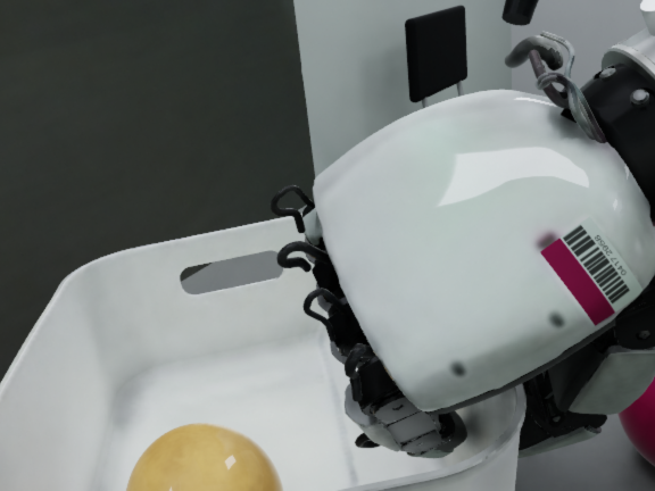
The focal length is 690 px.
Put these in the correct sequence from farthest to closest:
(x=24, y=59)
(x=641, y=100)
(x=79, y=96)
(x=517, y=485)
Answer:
(x=79, y=96), (x=24, y=59), (x=517, y=485), (x=641, y=100)

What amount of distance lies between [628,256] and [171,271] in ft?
1.07

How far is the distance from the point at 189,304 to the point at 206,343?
3.1cm

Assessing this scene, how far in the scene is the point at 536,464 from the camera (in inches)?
14.22

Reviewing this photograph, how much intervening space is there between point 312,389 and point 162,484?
166mm

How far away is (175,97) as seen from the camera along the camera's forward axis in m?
0.88

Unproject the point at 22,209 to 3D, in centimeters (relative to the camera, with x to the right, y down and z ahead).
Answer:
(-31.6, -3.7, 70.3)

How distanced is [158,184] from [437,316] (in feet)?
2.36

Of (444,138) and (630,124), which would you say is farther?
(444,138)

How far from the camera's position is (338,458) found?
36.1 cm

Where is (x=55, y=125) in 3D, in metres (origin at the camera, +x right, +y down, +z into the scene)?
(-0.291, -0.128, 0.727)

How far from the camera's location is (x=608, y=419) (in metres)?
0.39

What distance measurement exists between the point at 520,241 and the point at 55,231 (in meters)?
0.65

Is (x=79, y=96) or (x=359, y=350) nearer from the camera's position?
(x=359, y=350)

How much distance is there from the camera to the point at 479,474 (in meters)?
0.21

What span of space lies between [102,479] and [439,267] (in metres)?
0.26

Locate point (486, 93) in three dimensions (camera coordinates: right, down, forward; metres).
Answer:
(0.051, -0.049, 0.227)

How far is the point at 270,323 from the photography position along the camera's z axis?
47.7 centimetres

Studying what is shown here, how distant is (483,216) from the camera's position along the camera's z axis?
0.661 feet

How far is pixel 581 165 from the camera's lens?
196mm

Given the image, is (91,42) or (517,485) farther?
(91,42)

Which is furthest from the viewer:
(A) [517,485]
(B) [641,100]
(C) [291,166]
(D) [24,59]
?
(C) [291,166]

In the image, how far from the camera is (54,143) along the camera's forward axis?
72.8 cm
